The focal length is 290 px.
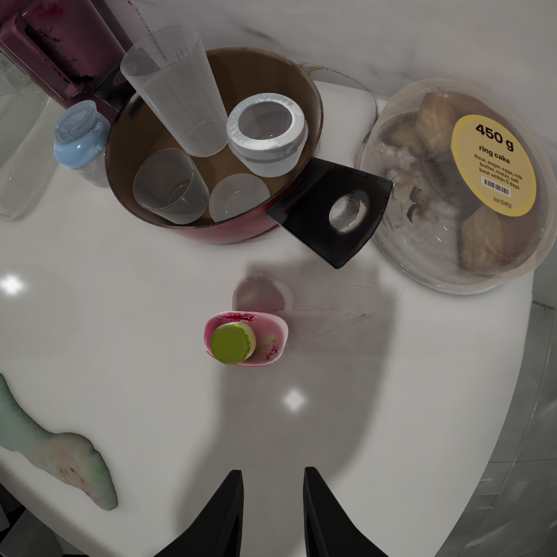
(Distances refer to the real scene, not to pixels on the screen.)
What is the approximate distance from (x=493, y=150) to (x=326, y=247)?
0.16 metres

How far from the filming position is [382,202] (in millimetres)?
170

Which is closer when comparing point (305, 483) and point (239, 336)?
point (305, 483)

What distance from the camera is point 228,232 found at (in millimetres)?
205

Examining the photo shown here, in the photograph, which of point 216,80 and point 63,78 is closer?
point 63,78

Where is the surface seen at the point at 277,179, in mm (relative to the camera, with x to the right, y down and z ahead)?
(-1, -92, 259)

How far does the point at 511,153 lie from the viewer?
16.7 cm

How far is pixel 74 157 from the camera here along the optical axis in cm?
20.0

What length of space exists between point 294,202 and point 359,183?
0.05m

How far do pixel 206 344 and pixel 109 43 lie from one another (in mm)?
317

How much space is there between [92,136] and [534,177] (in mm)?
387

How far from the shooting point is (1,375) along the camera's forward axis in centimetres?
26.7

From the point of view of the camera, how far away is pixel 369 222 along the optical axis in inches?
6.72

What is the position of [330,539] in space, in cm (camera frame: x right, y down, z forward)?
(1.1, 5.3, 4.0)

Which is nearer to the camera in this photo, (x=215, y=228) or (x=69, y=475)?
(x=215, y=228)

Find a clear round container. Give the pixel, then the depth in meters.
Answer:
[379,243], 0.238 meters

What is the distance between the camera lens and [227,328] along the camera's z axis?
0.461 feet

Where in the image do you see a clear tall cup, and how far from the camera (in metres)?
(184, 67), 0.149 metres

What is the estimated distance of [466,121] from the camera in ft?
0.57

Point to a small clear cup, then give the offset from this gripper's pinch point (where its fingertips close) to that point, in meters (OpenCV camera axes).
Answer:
(179, 187), offset (-0.097, -0.156, 0.187)
